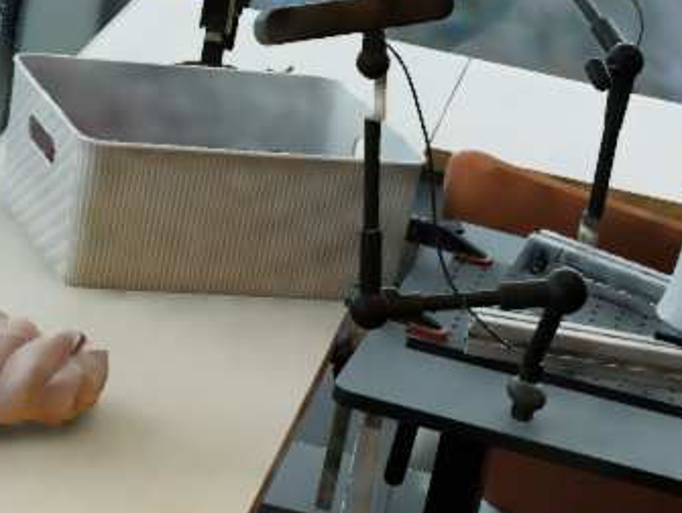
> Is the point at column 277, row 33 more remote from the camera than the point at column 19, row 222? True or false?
False.
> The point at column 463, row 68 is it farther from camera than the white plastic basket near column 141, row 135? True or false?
True.
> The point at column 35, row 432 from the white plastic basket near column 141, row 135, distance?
0.7 m.
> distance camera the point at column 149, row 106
3.5 m.
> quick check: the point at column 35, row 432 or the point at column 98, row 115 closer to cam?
The point at column 35, row 432.
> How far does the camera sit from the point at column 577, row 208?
3.8 m.
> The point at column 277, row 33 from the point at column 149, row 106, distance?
0.8 m.
